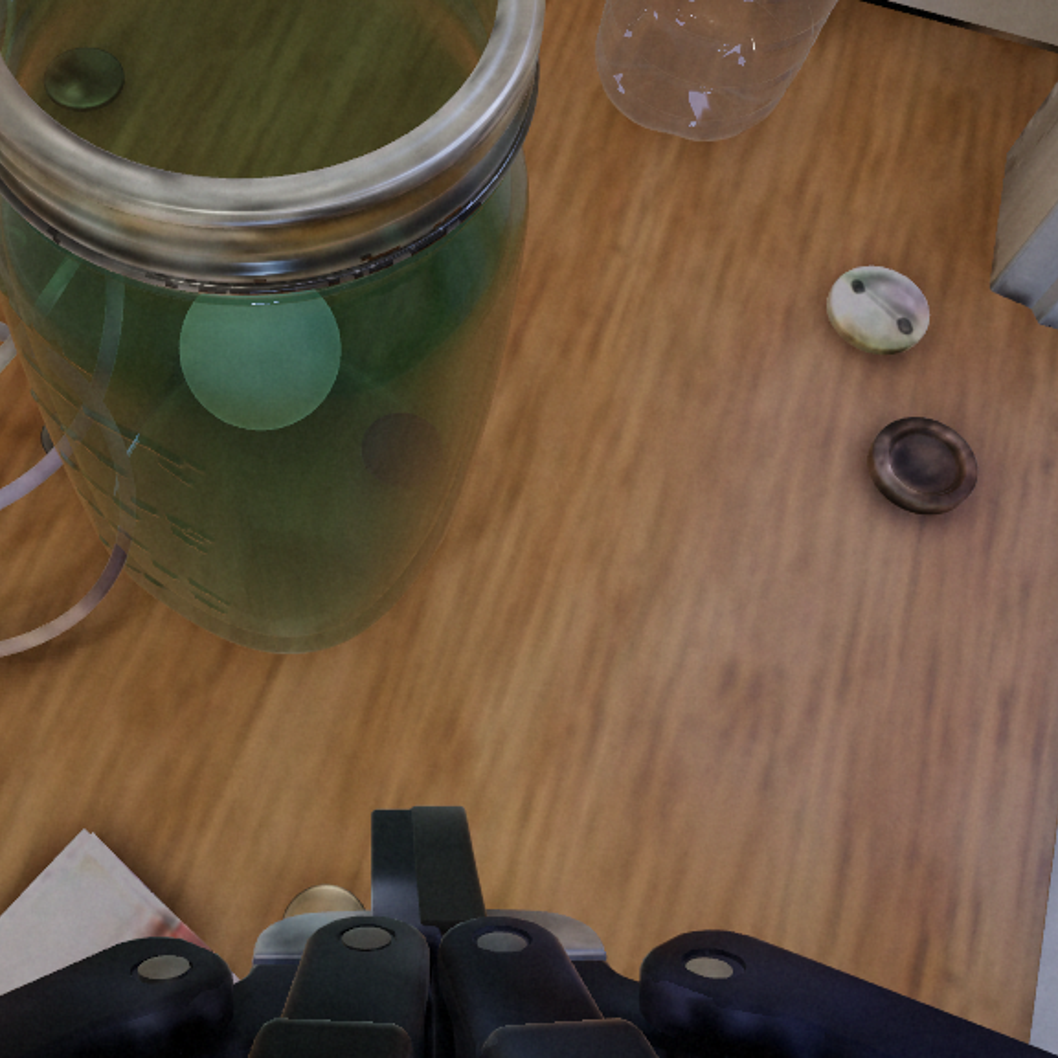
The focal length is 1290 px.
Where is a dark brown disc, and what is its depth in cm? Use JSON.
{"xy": [932, 476], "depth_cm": 33.8}
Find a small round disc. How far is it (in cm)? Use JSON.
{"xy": [889, 324], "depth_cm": 35.7}
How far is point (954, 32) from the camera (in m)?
0.410
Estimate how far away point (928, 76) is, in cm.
40.2
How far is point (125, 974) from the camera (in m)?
0.114
